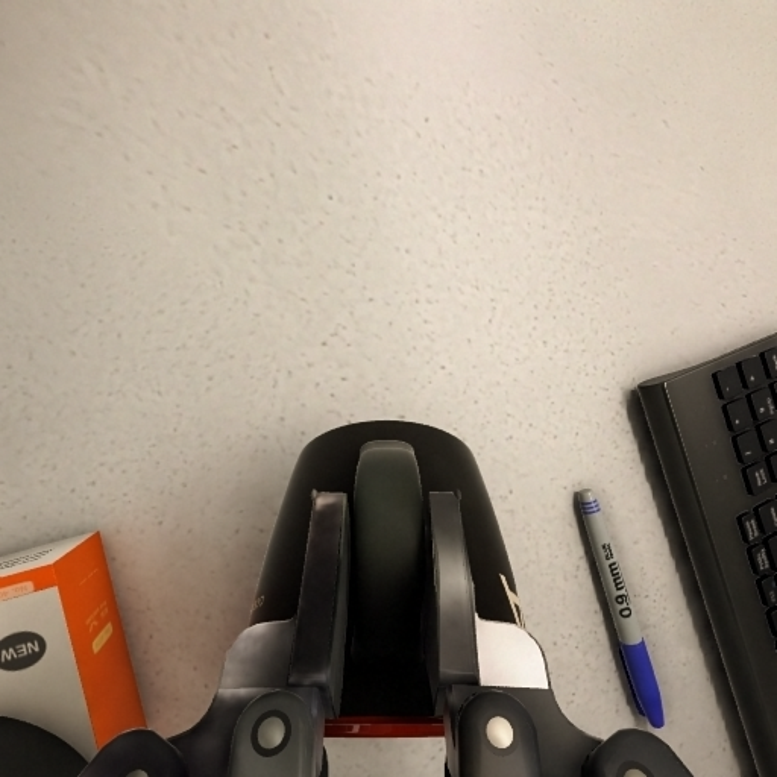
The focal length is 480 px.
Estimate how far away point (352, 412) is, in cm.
24.7
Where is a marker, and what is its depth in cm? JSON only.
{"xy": [629, 619], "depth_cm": 25.9}
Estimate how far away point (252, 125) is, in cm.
24.1
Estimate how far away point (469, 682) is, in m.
0.079
